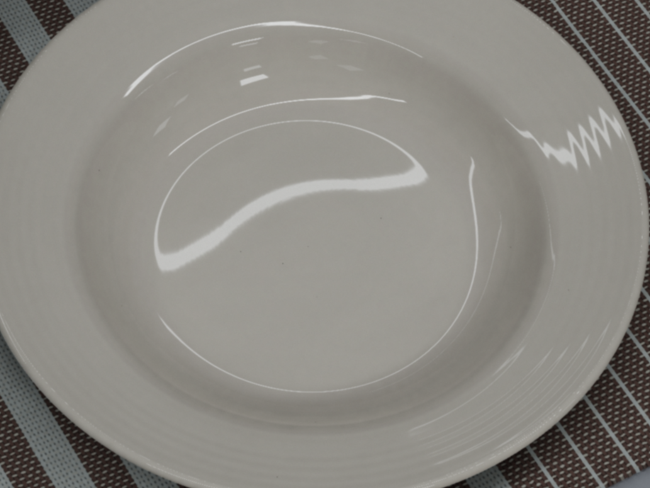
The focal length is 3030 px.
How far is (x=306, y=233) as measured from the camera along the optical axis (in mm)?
984

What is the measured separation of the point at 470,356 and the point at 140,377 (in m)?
0.10

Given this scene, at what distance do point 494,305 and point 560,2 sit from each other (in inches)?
5.37

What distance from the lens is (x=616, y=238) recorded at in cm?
95.8

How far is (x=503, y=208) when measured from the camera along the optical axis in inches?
38.87

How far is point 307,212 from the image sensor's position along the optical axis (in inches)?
38.91

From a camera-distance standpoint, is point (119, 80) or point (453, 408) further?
point (119, 80)

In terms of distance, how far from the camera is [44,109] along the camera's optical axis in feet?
3.21

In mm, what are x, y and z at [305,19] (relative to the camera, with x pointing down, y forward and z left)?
(-75, 1008, 7)

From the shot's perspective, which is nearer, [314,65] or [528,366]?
[528,366]

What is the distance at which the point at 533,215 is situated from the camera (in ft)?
3.20

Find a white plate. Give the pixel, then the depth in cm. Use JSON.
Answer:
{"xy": [416, 205], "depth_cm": 99.2}

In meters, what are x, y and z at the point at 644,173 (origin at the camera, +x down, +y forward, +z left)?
(-0.024, 1.015, -0.107)

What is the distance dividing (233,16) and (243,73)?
0.02 metres

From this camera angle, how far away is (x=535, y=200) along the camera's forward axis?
0.98 meters

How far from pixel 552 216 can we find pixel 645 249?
3.4cm

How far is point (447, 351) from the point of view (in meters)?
0.96
